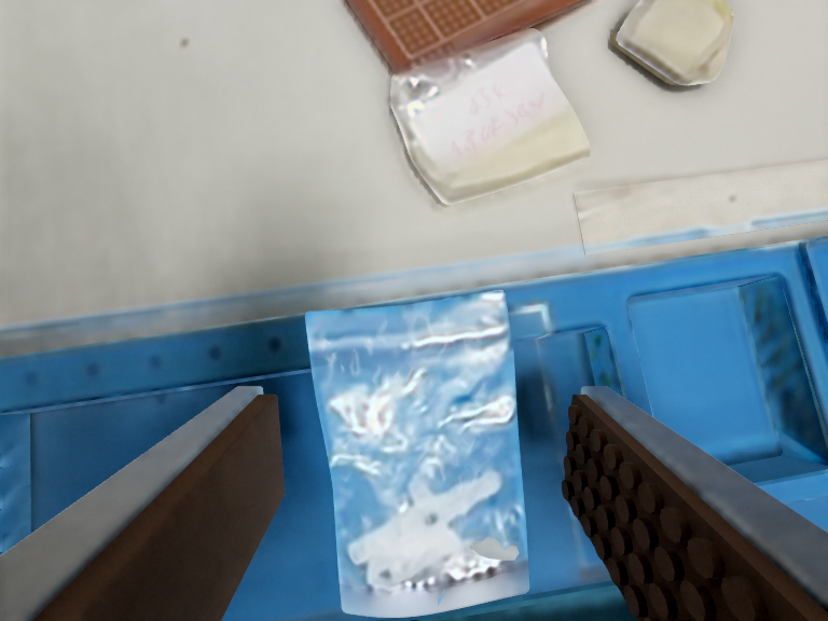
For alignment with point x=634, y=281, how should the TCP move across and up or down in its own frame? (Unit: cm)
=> right: 4.5 cm and up: 2.7 cm
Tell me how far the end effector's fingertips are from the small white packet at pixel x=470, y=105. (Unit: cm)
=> 7.7 cm
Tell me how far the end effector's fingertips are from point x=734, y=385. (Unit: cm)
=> 7.4 cm
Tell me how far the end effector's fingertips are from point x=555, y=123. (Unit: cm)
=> 8.0 cm
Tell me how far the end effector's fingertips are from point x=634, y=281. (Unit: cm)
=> 5.5 cm
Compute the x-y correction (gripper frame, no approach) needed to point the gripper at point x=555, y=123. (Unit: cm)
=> right: 3.3 cm and up: 6.4 cm
